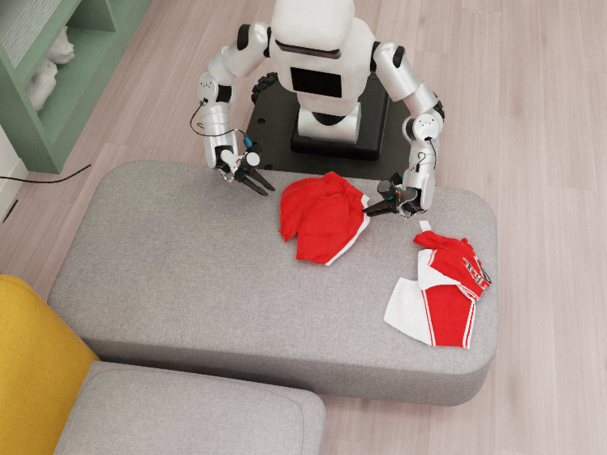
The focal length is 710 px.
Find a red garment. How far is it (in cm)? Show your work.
Pixel: (327, 234)
Endpoints: (297, 243), (347, 181)
Size in pixels = √((347 − 297)² + (243 − 181)²) = 80 px
Actual size ≈ 21.8 cm
Distance = focal length × actual size ÷ size in pixels = 710 × 21.8 ÷ 80 = 193.5 cm
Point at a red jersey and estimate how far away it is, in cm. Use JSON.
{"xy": [441, 276], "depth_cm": 178.6}
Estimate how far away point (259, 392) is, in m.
1.644
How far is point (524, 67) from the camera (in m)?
2.915
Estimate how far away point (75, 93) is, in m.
2.541
